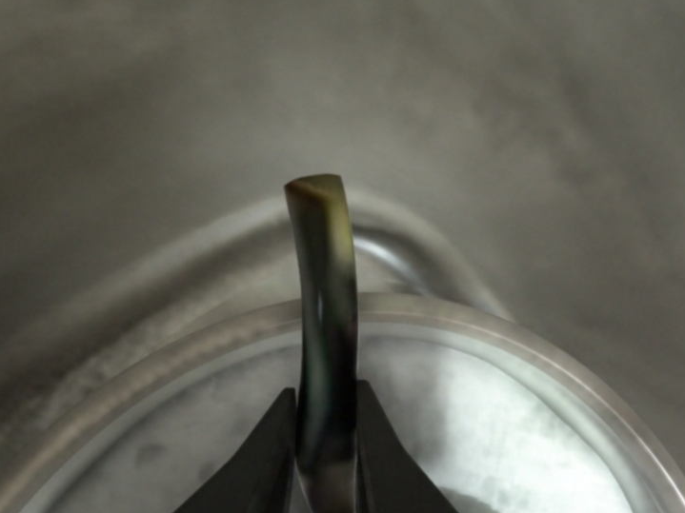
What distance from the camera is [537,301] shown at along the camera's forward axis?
0.198 meters

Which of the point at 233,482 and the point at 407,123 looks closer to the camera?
the point at 233,482

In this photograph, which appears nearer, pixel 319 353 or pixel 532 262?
pixel 319 353

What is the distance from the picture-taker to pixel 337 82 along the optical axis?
13.8 cm

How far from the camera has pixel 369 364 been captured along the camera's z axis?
0.488 ft

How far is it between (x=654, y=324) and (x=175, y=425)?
180mm

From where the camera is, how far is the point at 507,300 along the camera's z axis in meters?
0.217

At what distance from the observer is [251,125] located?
142 millimetres

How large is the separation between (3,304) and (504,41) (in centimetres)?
19.4

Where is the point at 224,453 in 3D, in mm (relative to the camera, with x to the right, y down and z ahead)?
(-39, 66, 132)

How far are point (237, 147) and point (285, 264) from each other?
3.92 inches

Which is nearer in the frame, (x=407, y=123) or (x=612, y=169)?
(x=612, y=169)

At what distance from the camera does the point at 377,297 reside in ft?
0.441

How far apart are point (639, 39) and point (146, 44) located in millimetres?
122

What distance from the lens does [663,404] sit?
0.170m

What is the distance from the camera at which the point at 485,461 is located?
150 mm

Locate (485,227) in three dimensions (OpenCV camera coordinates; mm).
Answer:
(70, -14, 195)
